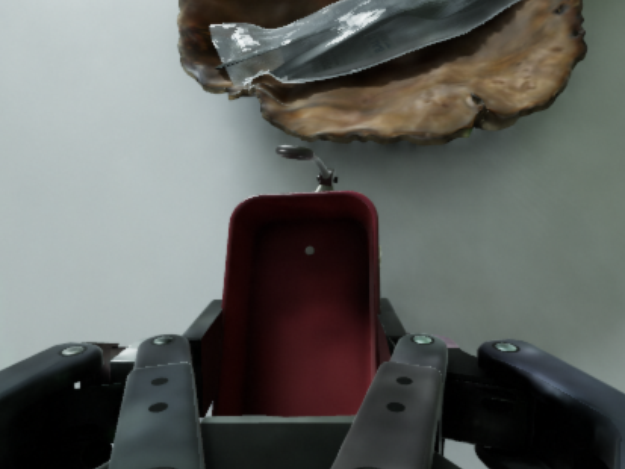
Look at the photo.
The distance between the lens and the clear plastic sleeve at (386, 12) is 25.1 centimeters.
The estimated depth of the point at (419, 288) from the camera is 24.3 centimeters.
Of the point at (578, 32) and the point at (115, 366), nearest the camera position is the point at (115, 366).
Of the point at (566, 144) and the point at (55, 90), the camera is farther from the point at (55, 90).
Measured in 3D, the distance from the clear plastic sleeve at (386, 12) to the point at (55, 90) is 24.0 centimeters.
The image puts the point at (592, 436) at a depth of 7.4 centimeters.
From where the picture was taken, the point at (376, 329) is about 12.9 centimeters away.
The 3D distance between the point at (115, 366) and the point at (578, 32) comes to 25.5 centimeters.
